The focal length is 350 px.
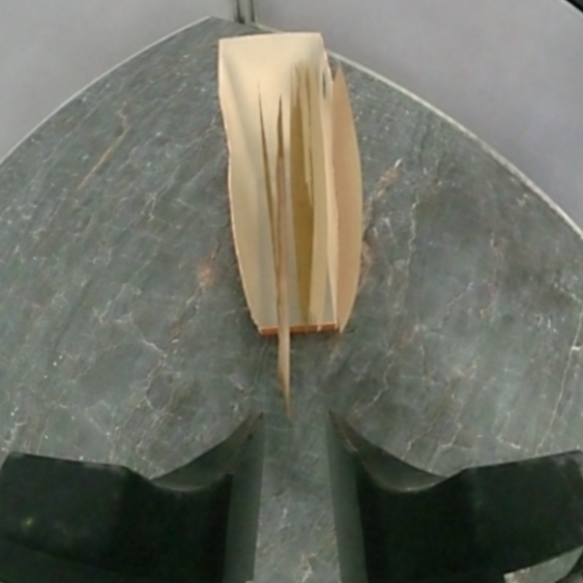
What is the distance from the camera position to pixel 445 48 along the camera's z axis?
297mm

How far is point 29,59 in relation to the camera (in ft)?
0.899

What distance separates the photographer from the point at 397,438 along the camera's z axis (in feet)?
0.656

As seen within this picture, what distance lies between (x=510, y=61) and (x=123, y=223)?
38.5 centimetres

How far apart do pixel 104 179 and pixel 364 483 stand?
32.1cm

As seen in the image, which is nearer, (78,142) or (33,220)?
(33,220)

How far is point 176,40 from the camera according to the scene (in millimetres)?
378

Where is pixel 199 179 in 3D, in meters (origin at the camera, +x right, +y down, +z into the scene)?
(-0.075, -0.094, 0.277)

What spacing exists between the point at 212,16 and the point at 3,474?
0.569 m

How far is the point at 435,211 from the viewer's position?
10.29 inches

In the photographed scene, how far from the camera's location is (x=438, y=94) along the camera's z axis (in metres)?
0.352

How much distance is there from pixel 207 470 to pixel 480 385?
0.666 feet

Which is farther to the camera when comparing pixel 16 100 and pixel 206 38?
pixel 206 38

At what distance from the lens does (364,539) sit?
2.43 inches

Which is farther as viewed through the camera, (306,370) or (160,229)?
(160,229)

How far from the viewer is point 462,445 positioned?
0.196m

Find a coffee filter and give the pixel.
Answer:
[284,380]

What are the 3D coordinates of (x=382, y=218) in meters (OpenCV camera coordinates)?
(0.067, -0.057, 0.259)
